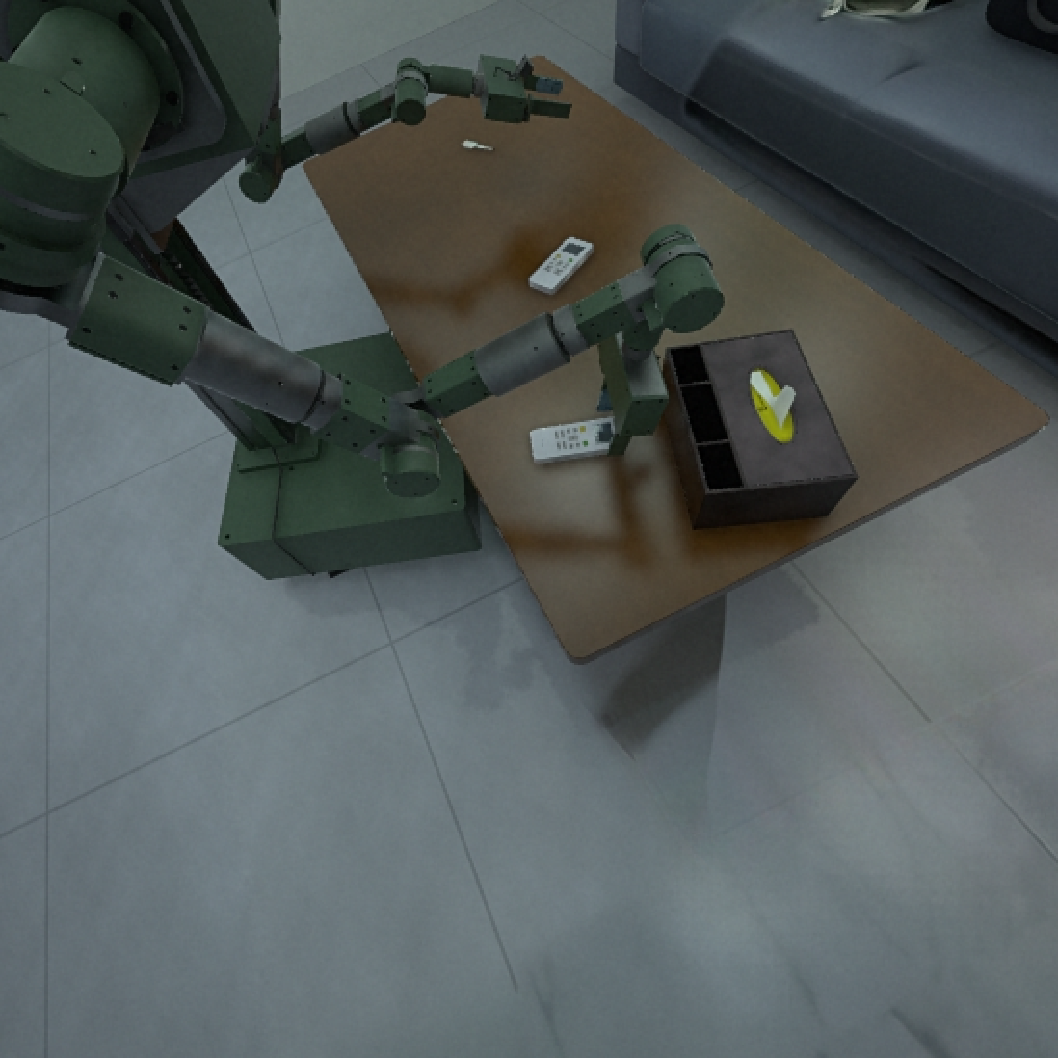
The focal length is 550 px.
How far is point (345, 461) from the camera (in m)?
1.147
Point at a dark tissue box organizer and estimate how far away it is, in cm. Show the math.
Location: (708, 376)
Endpoints: (744, 335), (773, 521)
Size in the image = √((773 − 744)² + (521 − 335)²) = 188 px
True size ≈ 25.1 cm
Depth = focal length × true size / size in the image = 550 × 25.1 / 188 = 73.4 cm
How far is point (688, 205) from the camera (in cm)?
103.6
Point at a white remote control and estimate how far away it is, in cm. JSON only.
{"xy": [542, 442], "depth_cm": 82.3}
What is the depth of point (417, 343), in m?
1.003
